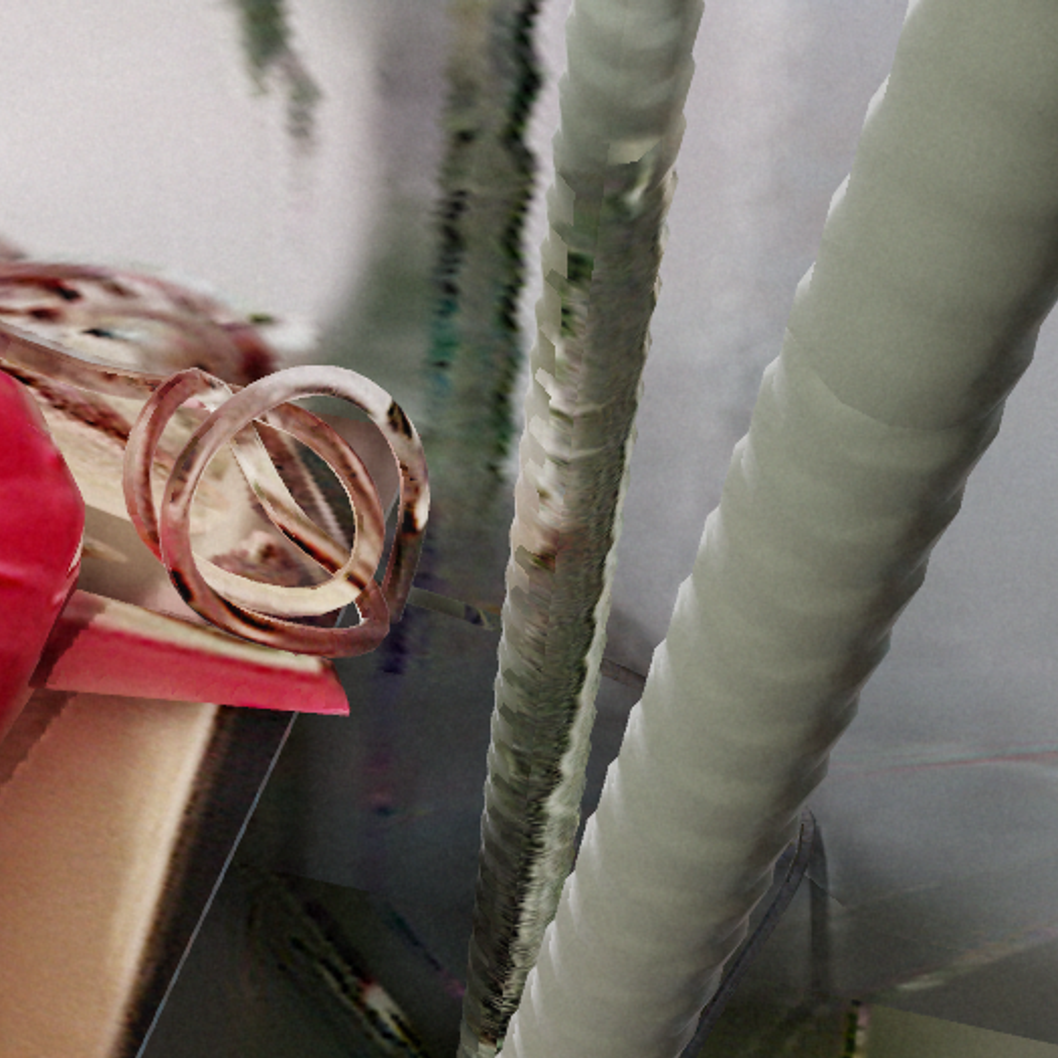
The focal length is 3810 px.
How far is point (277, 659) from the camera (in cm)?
87.7
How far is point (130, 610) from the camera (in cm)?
88.2
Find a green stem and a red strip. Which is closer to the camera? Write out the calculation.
Green stem: pixel (608, 350), depth ~ 77.2 cm
Red strip: pixel (146, 641), depth ~ 87.8 cm
Compare the depths: 77.2 < 87.8
Closer to the camera: green stem
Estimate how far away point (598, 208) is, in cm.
73.3
